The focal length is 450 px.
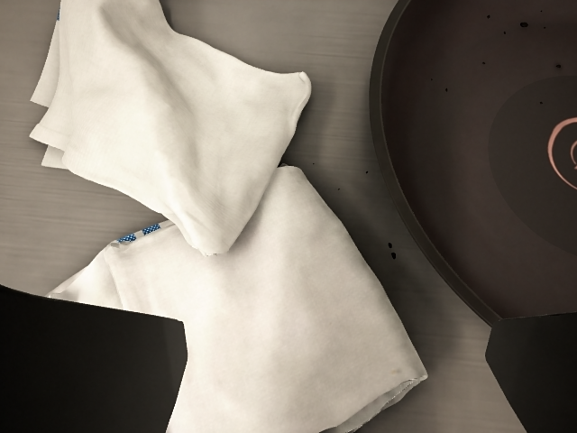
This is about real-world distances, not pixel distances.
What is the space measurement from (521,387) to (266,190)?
0.188 meters

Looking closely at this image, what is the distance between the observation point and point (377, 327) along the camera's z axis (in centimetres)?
23.0

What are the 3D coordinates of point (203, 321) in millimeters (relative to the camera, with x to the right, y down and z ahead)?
(-46, 57, 244)

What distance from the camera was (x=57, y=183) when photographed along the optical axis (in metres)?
0.294

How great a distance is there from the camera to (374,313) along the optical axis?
0.234m

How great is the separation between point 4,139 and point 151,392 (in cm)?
29.1

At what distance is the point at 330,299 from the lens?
0.246 metres

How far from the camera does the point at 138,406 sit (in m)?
0.077

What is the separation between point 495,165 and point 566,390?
0.788 ft

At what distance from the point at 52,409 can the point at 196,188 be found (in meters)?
0.192

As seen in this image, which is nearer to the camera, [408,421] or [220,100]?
[408,421]

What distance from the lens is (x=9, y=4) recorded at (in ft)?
1.139

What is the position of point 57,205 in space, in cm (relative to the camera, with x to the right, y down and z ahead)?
(-14.9, -0.7, 28.9)

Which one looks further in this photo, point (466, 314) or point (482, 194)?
point (482, 194)

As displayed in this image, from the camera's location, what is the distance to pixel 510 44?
0.328 m

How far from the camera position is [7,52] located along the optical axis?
1.086ft

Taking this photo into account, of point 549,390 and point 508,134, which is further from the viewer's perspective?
point 508,134
